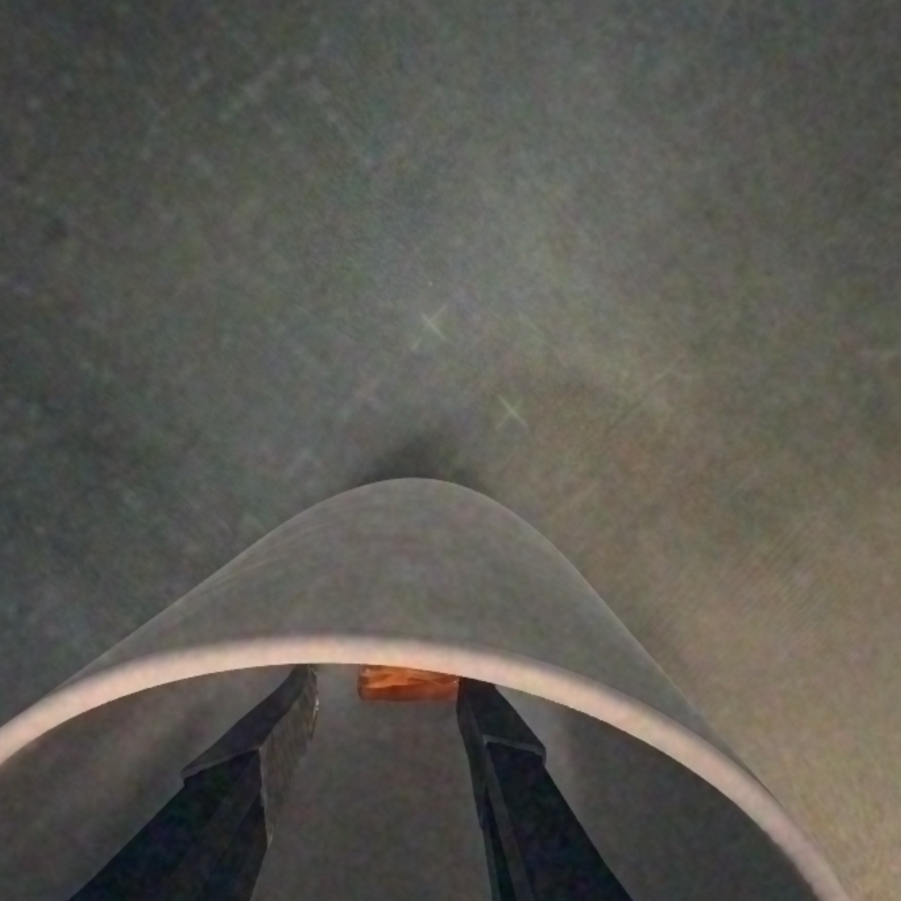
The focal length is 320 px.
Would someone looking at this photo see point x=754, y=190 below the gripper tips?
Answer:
No.
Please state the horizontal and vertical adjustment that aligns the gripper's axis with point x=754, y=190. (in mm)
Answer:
Right by 143 mm, then up by 167 mm.
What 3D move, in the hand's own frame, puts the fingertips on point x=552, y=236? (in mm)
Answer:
Right by 63 mm, then up by 151 mm, then forward by 51 mm.
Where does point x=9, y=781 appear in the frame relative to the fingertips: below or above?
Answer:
Below.
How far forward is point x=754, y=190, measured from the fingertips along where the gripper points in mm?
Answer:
49 mm.
